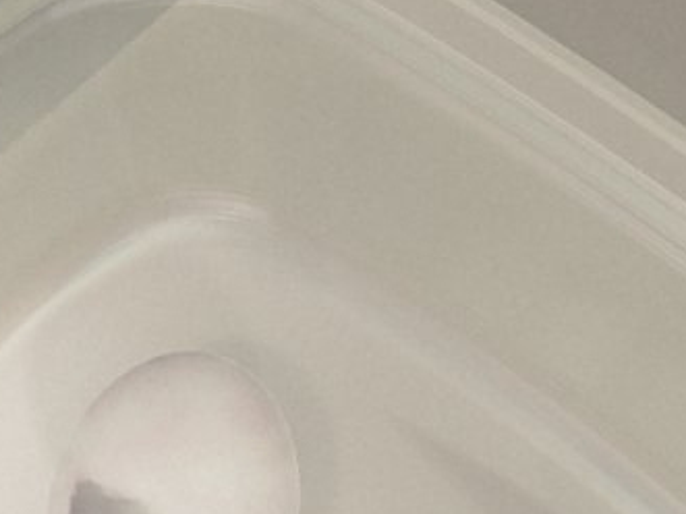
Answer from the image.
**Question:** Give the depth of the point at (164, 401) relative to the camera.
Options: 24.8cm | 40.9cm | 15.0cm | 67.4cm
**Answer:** 15.0cm

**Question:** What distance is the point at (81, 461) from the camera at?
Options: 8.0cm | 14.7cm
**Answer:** 14.7cm

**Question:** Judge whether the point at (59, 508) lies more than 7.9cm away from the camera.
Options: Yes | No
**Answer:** Yes

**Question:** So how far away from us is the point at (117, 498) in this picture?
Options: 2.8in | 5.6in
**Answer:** 5.6in

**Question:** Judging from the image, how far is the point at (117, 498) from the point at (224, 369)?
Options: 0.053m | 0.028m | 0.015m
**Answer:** 0.028m

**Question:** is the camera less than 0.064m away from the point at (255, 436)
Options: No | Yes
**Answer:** No

